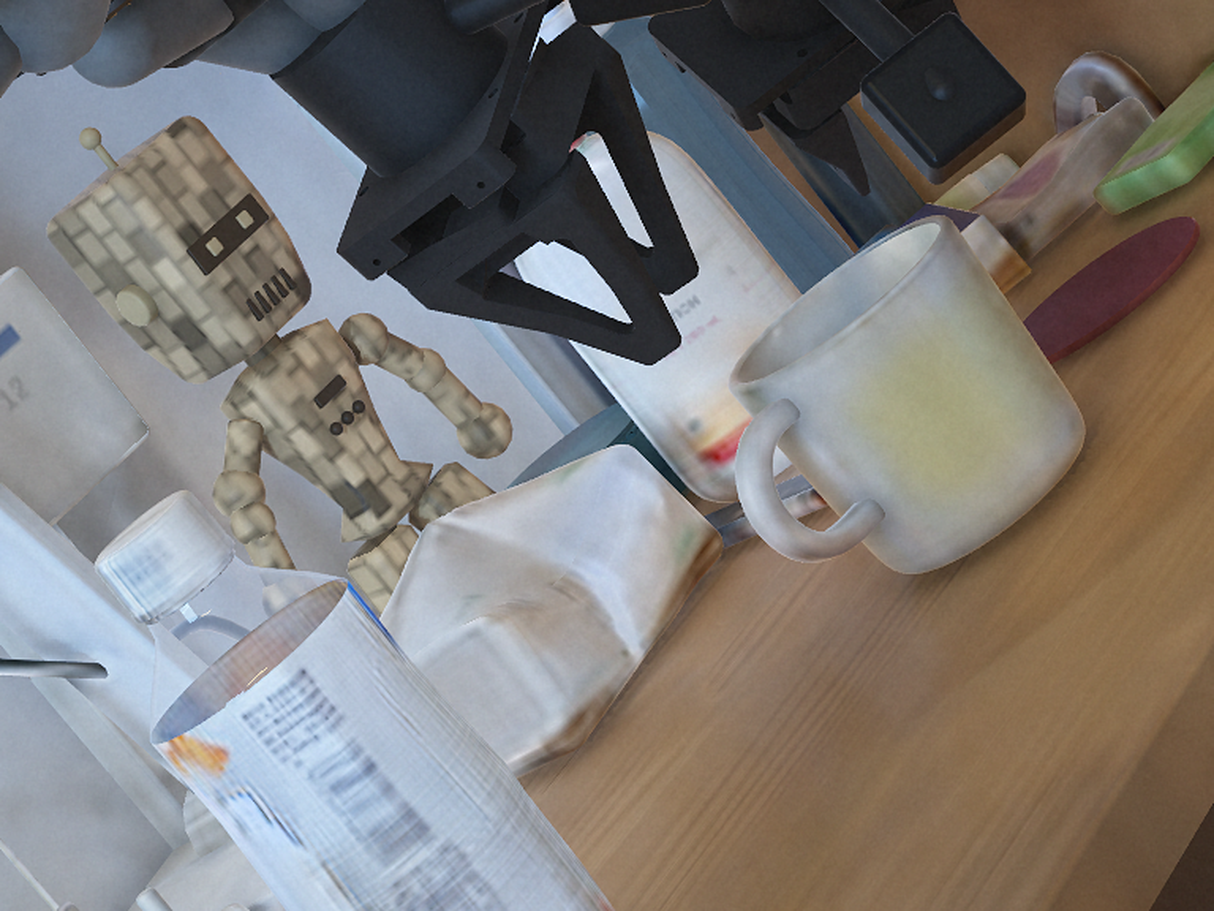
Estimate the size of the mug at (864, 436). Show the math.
Actual size ≈ 10.8 cm
Edge pixels: (747, 517), (1025, 327)
Apparent size = √((1025 - 747)² + (517 - 327)²) = 337 px
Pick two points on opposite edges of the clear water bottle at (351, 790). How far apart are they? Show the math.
Actual size ≈ 6.0 cm
Edge pixels: (254, 869), (455, 707)
Apparent size = √((455 - 254)² + (869 - 707)²) = 258 px
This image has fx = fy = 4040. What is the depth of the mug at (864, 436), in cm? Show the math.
Distance = focal length × actual size / apparent size = 4040 × 10.8 / 337 = 129.5 cm
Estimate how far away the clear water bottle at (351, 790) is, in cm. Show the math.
Distance = focal length × actual size / apparent size = 4040 × 6.0 / 258 = 94.0 cm
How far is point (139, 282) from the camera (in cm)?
146.3
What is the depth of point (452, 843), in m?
0.929
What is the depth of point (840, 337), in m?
1.219
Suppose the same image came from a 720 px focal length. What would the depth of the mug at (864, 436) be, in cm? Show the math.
Distance = focal length × actual size / apparent size = 720 × 10.8 / 337 = 23.1 cm
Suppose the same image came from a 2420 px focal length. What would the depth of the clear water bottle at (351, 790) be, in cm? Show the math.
Distance = focal length × actual size / apparent size = 2420 × 6.0 / 258 = 56.3 cm
